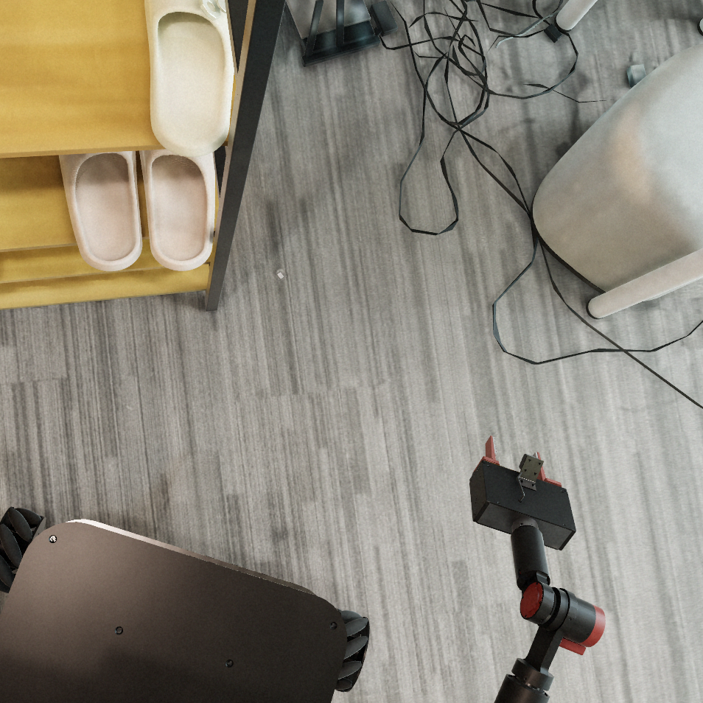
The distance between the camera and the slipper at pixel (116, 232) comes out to one hundred thirty-three centimetres.
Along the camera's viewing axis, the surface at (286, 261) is one hundred ninety-one centimetres out.
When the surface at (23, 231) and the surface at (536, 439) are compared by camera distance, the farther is the surface at (536, 439).
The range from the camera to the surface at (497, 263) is two hundred one centimetres.
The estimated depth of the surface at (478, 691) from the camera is one hundred eighty-five centimetres.
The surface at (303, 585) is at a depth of one hundred eighty-one centimetres.
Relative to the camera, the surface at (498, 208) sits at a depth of two hundred three centimetres.
